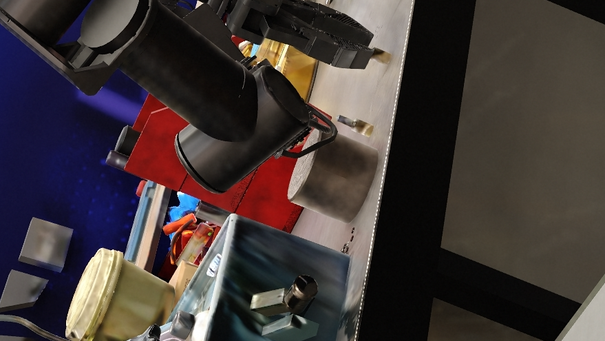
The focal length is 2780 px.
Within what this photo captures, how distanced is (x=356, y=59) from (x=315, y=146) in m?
0.45

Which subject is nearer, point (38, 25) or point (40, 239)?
point (38, 25)

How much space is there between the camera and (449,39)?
324.9 cm

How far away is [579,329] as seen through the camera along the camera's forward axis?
2.15m

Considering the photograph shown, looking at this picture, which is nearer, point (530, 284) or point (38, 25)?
point (38, 25)

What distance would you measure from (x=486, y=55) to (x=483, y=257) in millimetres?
444

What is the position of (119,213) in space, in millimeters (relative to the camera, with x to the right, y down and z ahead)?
(-257, 60, 3899)

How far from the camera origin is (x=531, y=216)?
4271 millimetres

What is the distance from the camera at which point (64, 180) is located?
389.9 cm

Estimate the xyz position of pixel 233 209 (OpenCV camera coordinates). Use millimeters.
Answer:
(-85, 47, 3424)

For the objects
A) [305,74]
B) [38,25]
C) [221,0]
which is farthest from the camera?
[305,74]

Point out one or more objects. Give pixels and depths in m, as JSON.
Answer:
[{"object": "grey cylinder", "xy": [336, 191], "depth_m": 3.085}]

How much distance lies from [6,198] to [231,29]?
731 millimetres

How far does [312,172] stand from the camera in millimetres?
3077

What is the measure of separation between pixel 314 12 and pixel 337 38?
0.05 m

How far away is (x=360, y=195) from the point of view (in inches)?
121.57

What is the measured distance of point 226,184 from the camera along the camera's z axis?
9.100ft

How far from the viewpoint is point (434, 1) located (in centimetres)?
328.4
